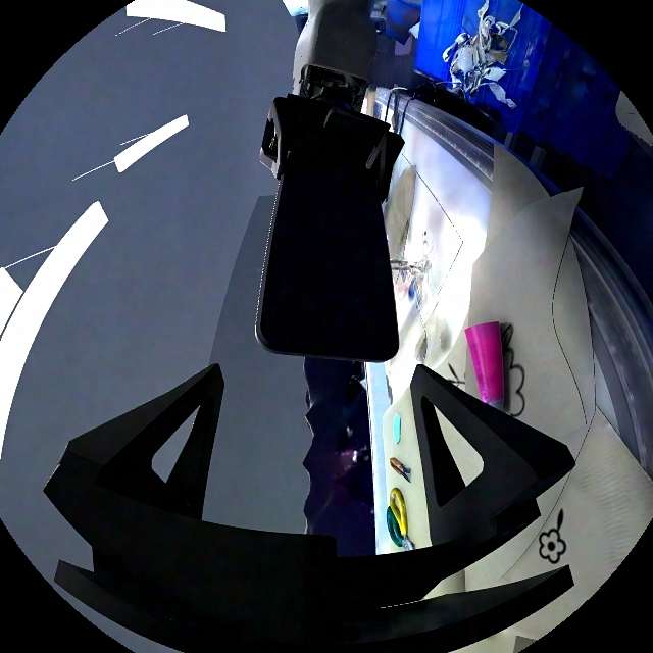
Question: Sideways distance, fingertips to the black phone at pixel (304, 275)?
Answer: Left by 0.6 centimeters.

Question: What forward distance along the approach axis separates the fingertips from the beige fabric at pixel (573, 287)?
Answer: 3.1 centimeters.

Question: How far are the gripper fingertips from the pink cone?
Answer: 17.2 centimeters.

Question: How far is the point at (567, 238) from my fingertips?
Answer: 19.6 centimeters.

